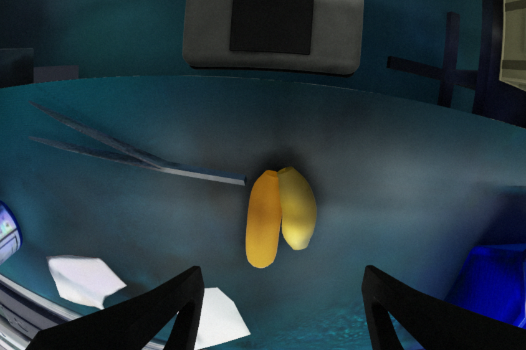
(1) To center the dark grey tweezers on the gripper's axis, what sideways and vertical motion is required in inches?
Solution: 2.5 in left / 1.4 in up
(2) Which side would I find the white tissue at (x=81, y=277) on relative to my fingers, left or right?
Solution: left
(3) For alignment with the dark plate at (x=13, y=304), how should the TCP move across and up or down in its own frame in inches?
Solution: 14.4 in left / 6.3 in down
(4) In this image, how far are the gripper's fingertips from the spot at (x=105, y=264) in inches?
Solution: about 6.3 in
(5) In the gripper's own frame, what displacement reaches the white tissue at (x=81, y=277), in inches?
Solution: 7.0 in left / 2.7 in down / 2.0 in forward
